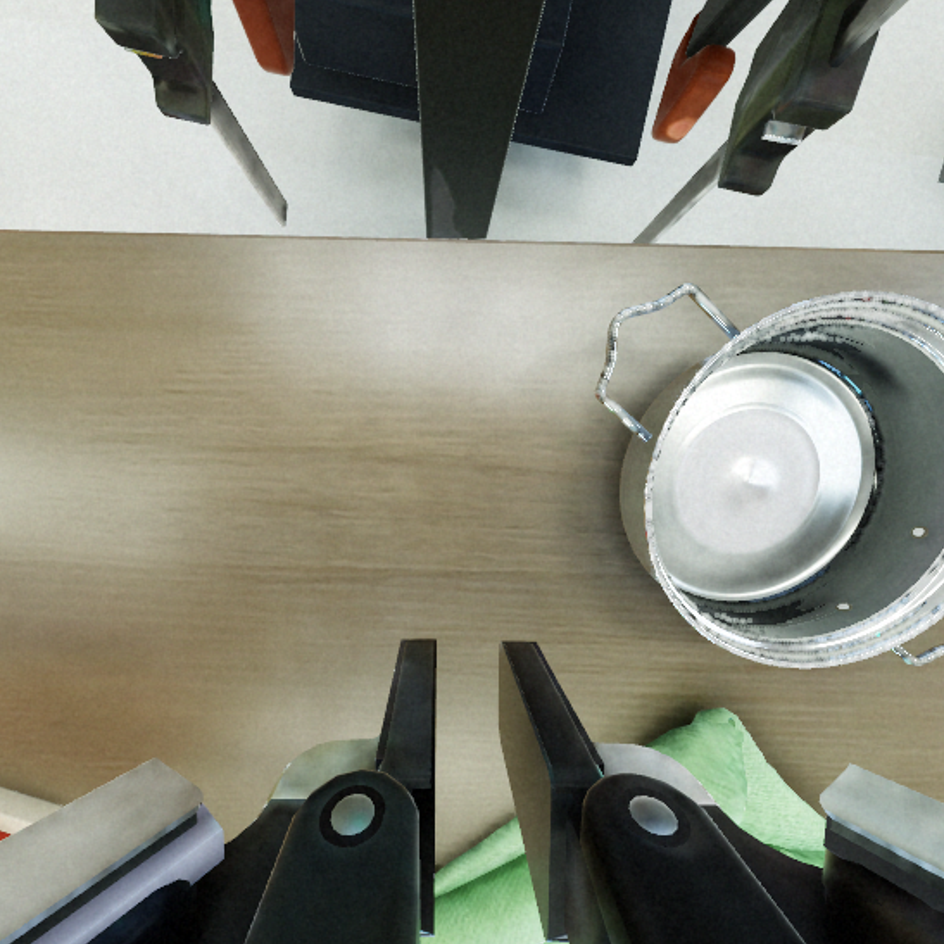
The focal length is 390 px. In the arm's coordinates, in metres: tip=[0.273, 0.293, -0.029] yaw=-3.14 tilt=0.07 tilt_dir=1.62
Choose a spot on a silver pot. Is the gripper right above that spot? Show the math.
Silver pot: at (805, 437)
Going straight down, the gripper lands at: (455, 583)
Gap right in the image ≈ 0.115 m
Gap up in the image ≈ 0.052 m
Image right, in the arm's axes = (cos(yaw), sin(yaw)) = (cos(-3.14), sin(-3.14)) = (-1.000, -0.002)
Image up, in the arm's axes = (-sin(yaw), cos(yaw)) = (0.002, -1.000)
Move = gap right × image right + gap up × image up = 0.115 × (-1.000, -0.002) + 0.052 × (0.002, -1.000) = (-0.115, -0.052) m
New position = tip + move = (0.273, 0.293) + (-0.115, -0.052) = (0.158, 0.241) m
Length of the move = √((-0.115)² + (-0.052)²) = 0.126 m
Lined up (within 0.02 m)? 0.126 ≥ 0.02, so no
